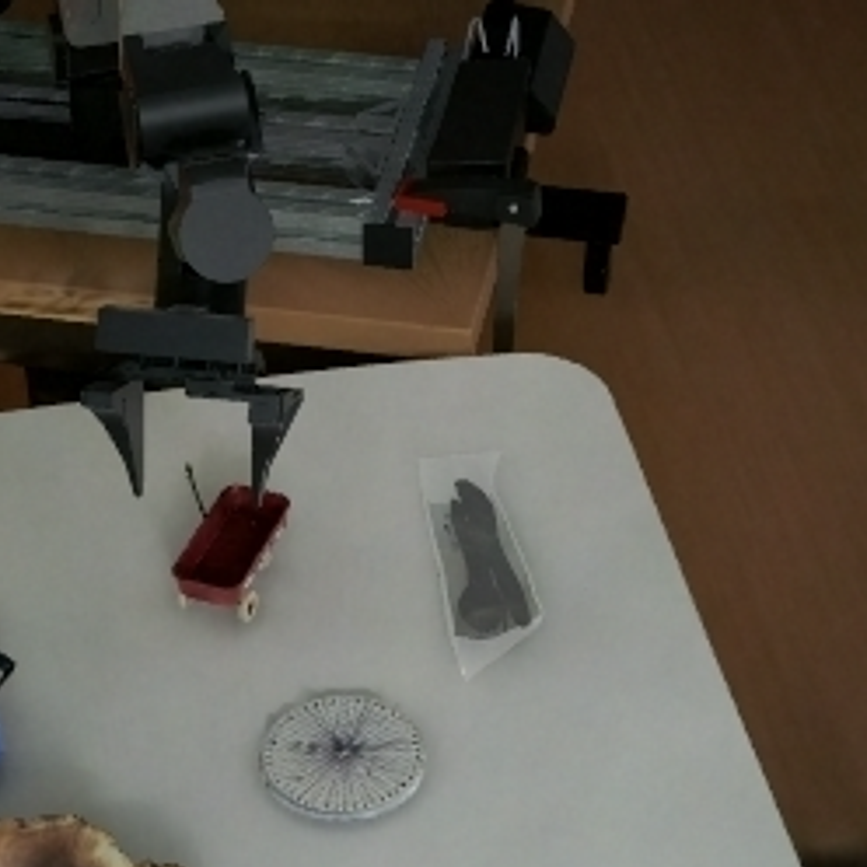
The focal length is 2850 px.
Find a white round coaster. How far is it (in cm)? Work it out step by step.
Position in the image: (358, 725)
Edge pixels: (259, 758), (426, 758)
Span in pixels = 426 - 259 = 167 px
Real span ≈ 10.4 cm
Depth = focal length * real span / span in pixels = 2850 * 10.4 / 167 = 177.5 cm
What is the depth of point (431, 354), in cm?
211.1
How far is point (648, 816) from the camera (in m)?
1.736
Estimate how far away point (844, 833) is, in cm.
270.7
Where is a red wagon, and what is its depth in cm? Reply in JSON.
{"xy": [215, 547], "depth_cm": 190.1}
